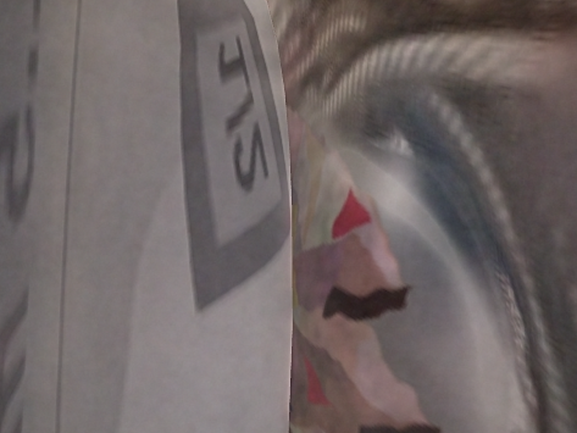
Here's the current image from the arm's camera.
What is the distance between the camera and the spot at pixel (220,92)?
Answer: 3.5 in
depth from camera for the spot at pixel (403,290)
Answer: 6.5 in
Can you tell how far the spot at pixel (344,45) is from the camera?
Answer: 7.2 in
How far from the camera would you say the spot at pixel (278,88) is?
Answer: 4.5 in
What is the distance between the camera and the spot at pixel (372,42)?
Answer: 6.6 in
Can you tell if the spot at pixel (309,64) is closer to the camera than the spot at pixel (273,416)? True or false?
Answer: false
